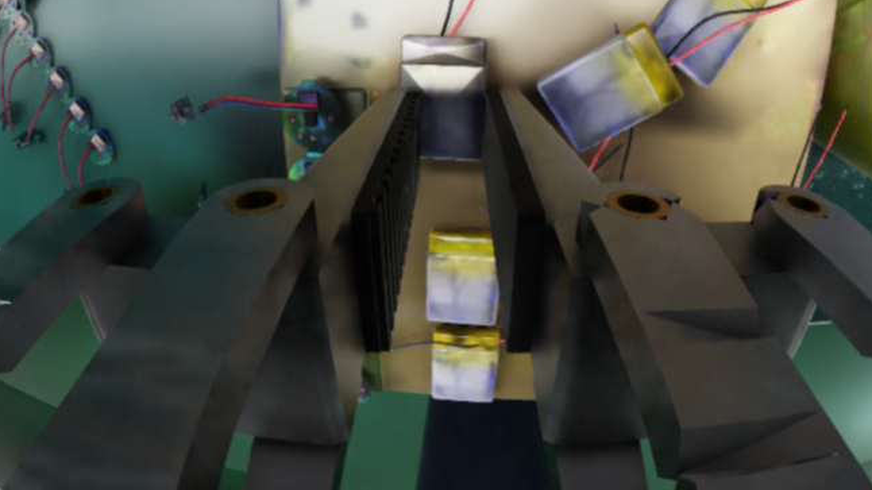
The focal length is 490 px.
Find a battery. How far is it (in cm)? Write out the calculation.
Position in the image: (456, 132)
Edge pixels: (407, 34), (487, 41)
Span in pixels = √((487 − 407)² + (41 − 34)²) = 80 px
Actual span ≈ 1.9 cm
Depth = focal length × actual span / span in pixels = 490 × 1.9 / 80 = 11.6 cm
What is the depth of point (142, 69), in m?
0.157
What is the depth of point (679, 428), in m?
0.019
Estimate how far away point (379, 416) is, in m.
1.277
